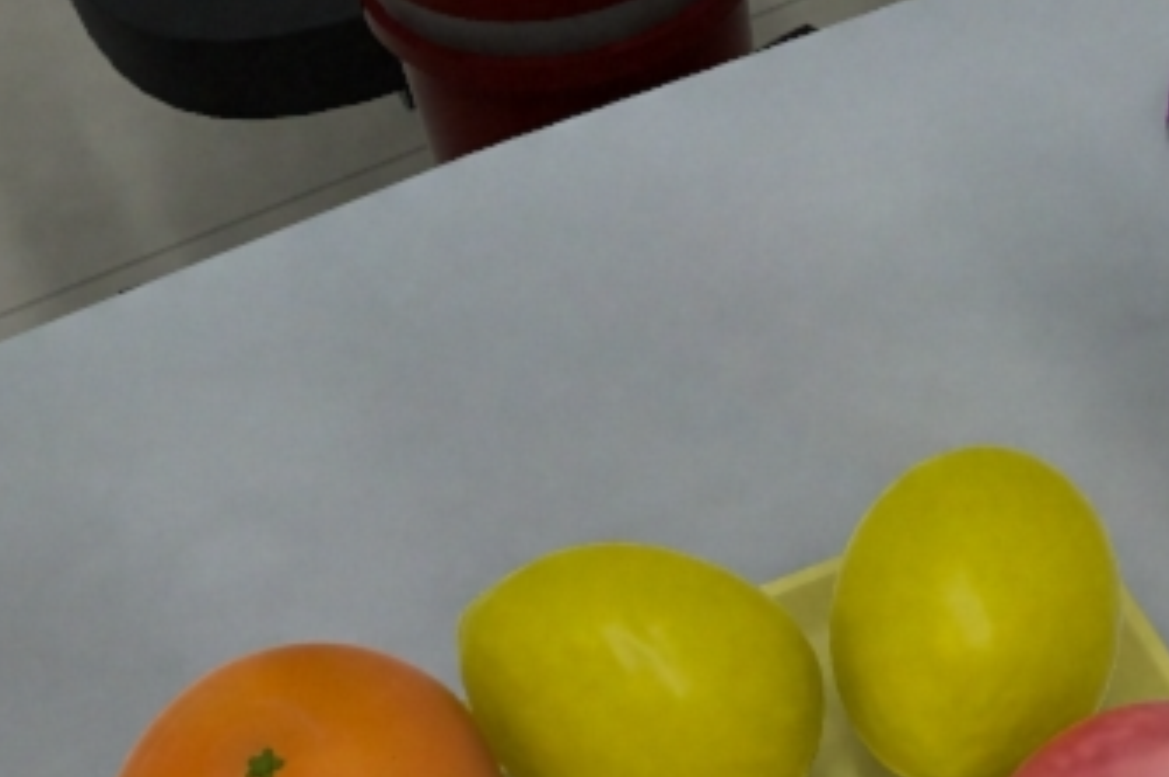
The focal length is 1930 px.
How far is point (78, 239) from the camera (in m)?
1.650
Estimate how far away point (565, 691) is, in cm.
36.6
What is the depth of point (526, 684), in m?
0.370
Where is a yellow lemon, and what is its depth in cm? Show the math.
Position in the image: (565, 656)
Edge pixels: (455, 632), (814, 752)
Size in the image = √((814 - 455)² + (752 - 632)²) = 379 px
Actual size ≈ 7.6 cm
Distance from the camera = focal length × actual size / size in the image = 1930 × 7.6 / 379 = 38.7 cm
